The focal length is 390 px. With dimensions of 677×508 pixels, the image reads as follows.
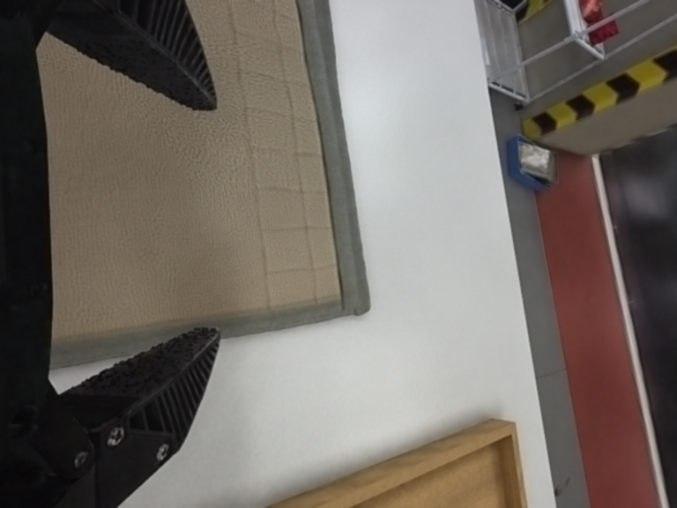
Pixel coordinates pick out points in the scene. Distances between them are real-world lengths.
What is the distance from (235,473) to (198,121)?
21.9 centimetres

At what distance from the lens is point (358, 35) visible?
359 mm

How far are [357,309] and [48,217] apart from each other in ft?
0.790

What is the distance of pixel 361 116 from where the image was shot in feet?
1.127

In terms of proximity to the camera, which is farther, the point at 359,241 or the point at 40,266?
the point at 359,241

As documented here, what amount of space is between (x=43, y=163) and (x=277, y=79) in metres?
0.252

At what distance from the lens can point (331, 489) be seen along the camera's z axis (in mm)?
256

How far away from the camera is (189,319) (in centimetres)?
23.7

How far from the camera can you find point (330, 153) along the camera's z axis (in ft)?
1.020

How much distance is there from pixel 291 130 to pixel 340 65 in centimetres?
9.2

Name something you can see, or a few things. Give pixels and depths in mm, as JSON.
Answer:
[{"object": "wooden tray", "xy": [420, 466], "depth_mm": 279}, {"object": "blue bin", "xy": [524, 167], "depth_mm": 1886}, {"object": "rack", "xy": [504, 73], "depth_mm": 1703}]

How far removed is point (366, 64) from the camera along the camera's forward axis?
0.358 m

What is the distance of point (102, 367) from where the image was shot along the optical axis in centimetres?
21.6

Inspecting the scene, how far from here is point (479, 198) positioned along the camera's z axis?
0.413 meters

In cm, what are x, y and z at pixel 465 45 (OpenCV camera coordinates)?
(15.2, -24.7, 45.1)

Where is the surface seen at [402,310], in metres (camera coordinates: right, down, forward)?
(0.055, 0.047, 0.329)

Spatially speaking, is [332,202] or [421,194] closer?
[332,202]
